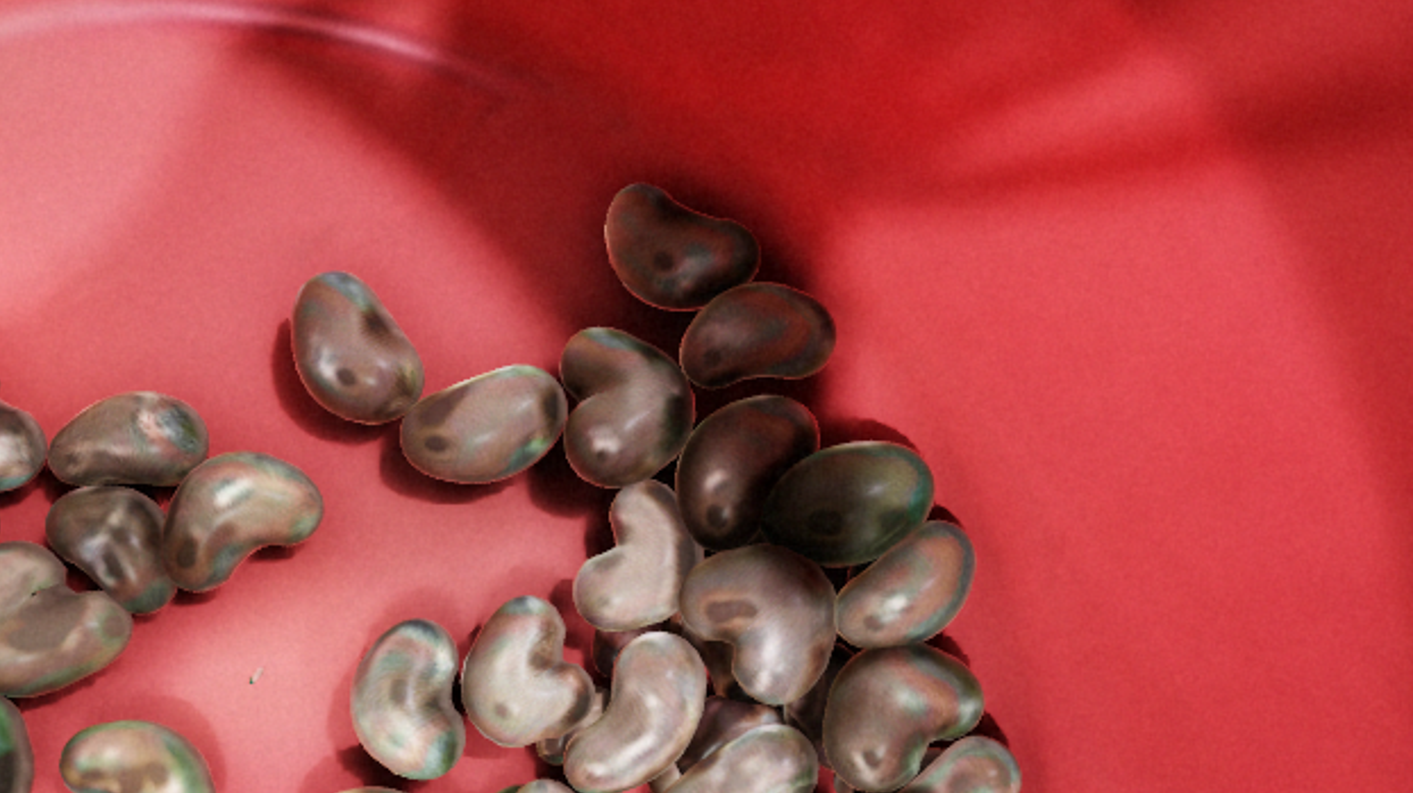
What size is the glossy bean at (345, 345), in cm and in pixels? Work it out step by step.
Physical span ≈ 3.2 cm
Edges: (302, 285), (396, 417)
Span in the image = √((396 − 302)² + (417 − 285)²) = 162 px
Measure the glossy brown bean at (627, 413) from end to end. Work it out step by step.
Physical span ≈ 3.0 cm
Edges: (623, 331), (632, 483)
Span in the image = √((632 − 623)² + (483 − 331)²) = 152 px
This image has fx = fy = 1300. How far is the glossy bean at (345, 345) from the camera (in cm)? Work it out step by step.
Depth = focal length × physical span ÷ span in the image = 1300 × 3.2 ÷ 162 = 25.7 cm
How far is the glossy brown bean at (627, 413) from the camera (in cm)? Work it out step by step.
Depth = focal length × physical span ÷ span in the image = 1300 × 3.0 ÷ 152 = 25.7 cm
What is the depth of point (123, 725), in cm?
24.3
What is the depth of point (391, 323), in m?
0.257
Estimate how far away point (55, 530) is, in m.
0.251
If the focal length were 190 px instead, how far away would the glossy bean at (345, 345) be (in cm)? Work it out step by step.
Depth = focal length × physical span ÷ span in the image = 190 × 3.2 ÷ 162 = 3.8 cm
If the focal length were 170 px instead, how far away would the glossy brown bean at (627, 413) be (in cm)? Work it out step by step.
Depth = focal length × physical span ÷ span in the image = 170 × 3.0 ÷ 152 = 3.4 cm
